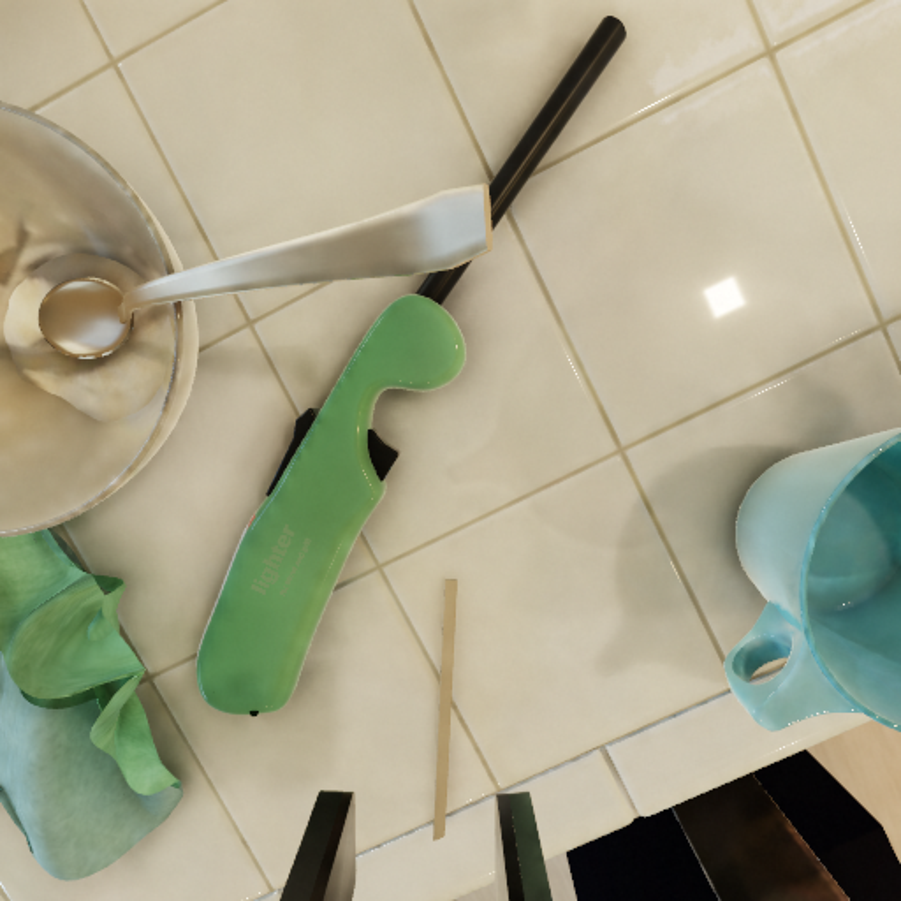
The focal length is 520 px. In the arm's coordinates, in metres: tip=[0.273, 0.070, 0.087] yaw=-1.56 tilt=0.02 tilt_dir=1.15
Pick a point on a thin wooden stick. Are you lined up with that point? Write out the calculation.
Thin wooden stick: at (440, 775)
Spot straight below the gripper: (442, 609)
Error right in the picture ≈ -0.001 m
Error up in the picture ≈ -0.073 m
Picture right, in the arm's axes = (cos(yaw), sin(yaw)) = (cos(-1.56), sin(-1.56)) = (0.011, -1.000)
Picture up, in the arm's axes = (-sin(yaw), cos(yaw)) = (1.000, 0.011)
Move = error right * picture right + error up * picture up = -0.001 * (0.011, -1.000) + (-0.073) * (1.000, 0.011) = (-0.073, 0.000) m
Target = tip + move = (0.273, 0.070) + (-0.073, 0.000) = (0.200, 0.070) m
Length of the move = sqrt((-0.073)^2 + 0.000^2) = 0.073 m
Lined up (within 0.02 m)? 0.073 >= 0.02, so no
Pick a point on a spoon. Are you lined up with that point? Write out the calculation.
Spoon: at (460, 234)
Spot straight below the gripper: (442, 609)
Error right in the picture ≈ 0.007 m
Error up in the picture ≈ 0.120 m
Picture right, in the arm's axes = (cos(yaw), sin(yaw)) = (cos(-1.56), sin(-1.56)) = (0.011, -1.000)
Picture up, in the arm's axes = (-sin(yaw), cos(yaw)) = (1.000, 0.011)
Move = error right * picture right + error up * picture up = 0.007 * (0.011, -1.000) + 0.120 * (1.000, 0.011) = (0.120, -0.006) m
Target = tip + move = (0.273, 0.070) + (0.120, -0.006) = (0.393, 0.064) m
Length of the move = sqrt(0.120^2 + (-0.006)^2) = 0.120 m
Lined up (within 0.02 m)? 0.120 >= 0.02, so no
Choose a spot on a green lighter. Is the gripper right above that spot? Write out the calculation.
Green lighter: at (324, 451)
Spot straight below the gripper: (442, 609)
Error right in the picture ≈ -0.042 m
Error up in the picture ≈ 0.069 m
Picture right, in the arm's axes = (cos(yaw), sin(yaw)) = (cos(-1.56), sin(-1.56)) = (0.011, -1.000)
Picture up, in the arm's axes = (-sin(yaw), cos(yaw)) = (1.000, 0.011)
Move = error right * picture right + error up * picture up = -0.042 * (0.011, -1.000) + 0.069 * (1.000, 0.011) = (0.069, 0.043) m
Target = tip + move = (0.273, 0.070) + (0.069, 0.043) = (0.342, 0.113) m
Length of the move = sqrt(0.069^2 + 0.043^2) = 0.081 m
Lined up (within 0.02 m)? 0.081 >= 0.02, so no
